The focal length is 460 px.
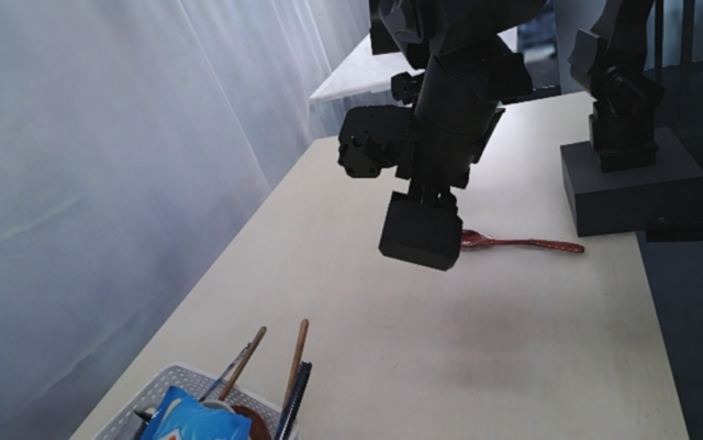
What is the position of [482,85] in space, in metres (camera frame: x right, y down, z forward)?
(0.080, -0.082, 0.282)

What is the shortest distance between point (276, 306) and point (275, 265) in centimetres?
11.3

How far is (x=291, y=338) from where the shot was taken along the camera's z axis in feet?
2.094

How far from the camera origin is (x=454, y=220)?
360 mm

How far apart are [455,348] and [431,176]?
249 mm

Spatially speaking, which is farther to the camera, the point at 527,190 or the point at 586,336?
the point at 527,190

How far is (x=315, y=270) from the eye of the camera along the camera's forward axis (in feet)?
2.482

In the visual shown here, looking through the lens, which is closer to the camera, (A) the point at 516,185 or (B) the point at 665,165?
(B) the point at 665,165

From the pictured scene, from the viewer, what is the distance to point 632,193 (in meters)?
0.568

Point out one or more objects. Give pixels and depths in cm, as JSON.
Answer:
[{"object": "dark red utensil", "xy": [471, 241], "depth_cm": 68.1}, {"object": "brown wooden utensil", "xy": [299, 355], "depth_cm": 42.2}]

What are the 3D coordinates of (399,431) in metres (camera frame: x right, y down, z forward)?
(0.049, 0.216, 0.470)

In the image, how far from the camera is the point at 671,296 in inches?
54.61

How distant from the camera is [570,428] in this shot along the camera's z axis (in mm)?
419

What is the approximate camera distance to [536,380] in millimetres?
469

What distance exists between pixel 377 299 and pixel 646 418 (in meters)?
0.336

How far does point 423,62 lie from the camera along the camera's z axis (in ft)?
1.179

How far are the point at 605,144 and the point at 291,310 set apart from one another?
488mm

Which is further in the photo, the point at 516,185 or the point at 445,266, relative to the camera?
the point at 516,185
